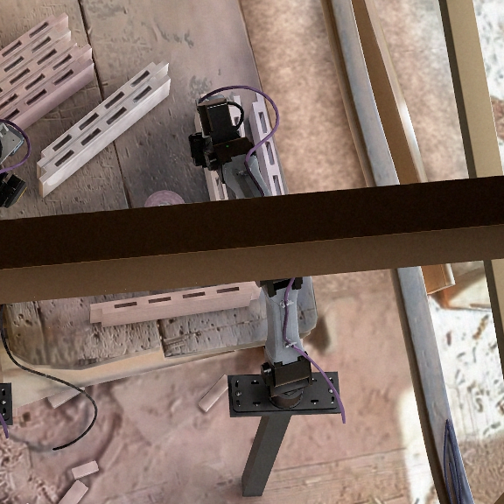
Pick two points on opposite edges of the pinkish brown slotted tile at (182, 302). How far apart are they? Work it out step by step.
Physical size ≈ 33.1 cm
Endpoints: (89, 316), (260, 291)
Size in pixels = √((260 − 89)² + (316 − 291)²) = 173 px
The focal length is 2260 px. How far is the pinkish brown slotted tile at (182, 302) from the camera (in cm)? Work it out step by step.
Distance = focal length × physical size / size in pixels = 2260 × 33.1 / 173 = 432.4 cm
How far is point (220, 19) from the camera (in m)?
4.557
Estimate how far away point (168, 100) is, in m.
4.495
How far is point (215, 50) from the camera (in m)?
4.534
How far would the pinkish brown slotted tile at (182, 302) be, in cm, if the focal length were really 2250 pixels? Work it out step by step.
Distance = focal length × physical size / size in pixels = 2250 × 33.1 / 173 = 430.5 cm
